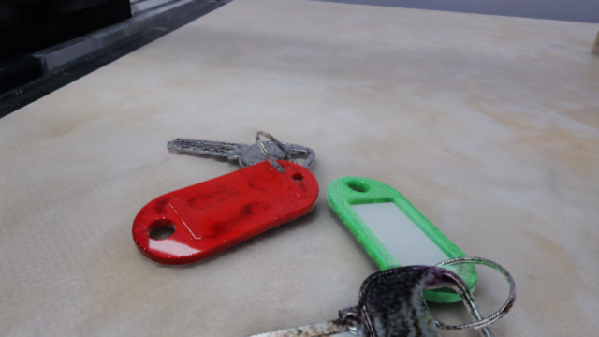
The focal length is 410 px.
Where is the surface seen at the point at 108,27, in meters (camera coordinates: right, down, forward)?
(-0.139, -0.103, 0.301)

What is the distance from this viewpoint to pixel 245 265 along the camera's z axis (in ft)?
0.30

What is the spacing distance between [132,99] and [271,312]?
129 millimetres

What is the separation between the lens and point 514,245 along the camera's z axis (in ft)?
0.34

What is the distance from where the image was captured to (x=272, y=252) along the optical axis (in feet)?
0.32

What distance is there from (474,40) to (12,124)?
1.051 ft

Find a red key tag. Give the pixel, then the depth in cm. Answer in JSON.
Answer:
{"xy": [252, 199], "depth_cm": 10.5}

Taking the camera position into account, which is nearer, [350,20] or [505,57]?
[505,57]

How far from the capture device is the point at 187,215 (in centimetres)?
9.9

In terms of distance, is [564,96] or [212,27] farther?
[212,27]

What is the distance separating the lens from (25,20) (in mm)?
228

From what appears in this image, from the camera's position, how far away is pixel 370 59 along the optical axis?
262mm

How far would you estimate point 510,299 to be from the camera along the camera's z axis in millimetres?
74

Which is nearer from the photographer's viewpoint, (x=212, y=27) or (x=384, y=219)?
(x=384, y=219)

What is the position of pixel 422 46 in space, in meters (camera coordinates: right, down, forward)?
(0.091, -0.090, 0.305)

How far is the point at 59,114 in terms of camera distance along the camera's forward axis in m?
0.16

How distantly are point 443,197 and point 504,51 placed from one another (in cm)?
23.6

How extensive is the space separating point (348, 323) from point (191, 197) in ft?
0.17
